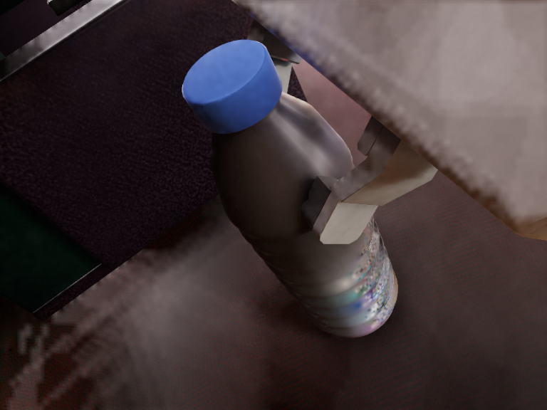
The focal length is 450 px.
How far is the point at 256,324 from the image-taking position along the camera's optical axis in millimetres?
294

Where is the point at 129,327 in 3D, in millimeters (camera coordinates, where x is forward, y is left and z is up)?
(336, 109, -92)

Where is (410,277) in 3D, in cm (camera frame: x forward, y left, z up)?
(27.2, -8.3, -4.4)

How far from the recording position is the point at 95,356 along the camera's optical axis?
33.0cm

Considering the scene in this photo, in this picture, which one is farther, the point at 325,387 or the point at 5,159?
the point at 5,159

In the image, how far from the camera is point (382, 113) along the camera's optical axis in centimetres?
11.3

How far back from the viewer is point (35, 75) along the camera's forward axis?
269 millimetres

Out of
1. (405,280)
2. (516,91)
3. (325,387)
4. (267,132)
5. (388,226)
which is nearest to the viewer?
(516,91)

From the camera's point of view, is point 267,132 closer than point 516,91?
No

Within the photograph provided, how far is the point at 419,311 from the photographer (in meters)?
0.256

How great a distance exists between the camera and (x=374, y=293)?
0.217m

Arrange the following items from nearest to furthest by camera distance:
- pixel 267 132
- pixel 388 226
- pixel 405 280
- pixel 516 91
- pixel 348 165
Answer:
pixel 516 91 → pixel 267 132 → pixel 348 165 → pixel 405 280 → pixel 388 226

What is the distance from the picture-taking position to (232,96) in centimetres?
12.9

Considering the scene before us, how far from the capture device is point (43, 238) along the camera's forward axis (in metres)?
0.338

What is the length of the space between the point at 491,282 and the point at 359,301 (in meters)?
0.089

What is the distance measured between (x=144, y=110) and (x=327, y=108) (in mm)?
172

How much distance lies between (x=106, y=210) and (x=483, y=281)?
26.4 centimetres

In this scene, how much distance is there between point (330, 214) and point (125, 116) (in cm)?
21.5

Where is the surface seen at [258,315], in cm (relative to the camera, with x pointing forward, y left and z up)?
(29.7, 1.0, -7.4)

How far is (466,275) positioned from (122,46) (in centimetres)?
25.2

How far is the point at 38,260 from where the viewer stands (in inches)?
13.63

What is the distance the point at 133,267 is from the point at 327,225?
0.274m

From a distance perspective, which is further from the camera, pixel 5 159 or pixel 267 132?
pixel 5 159
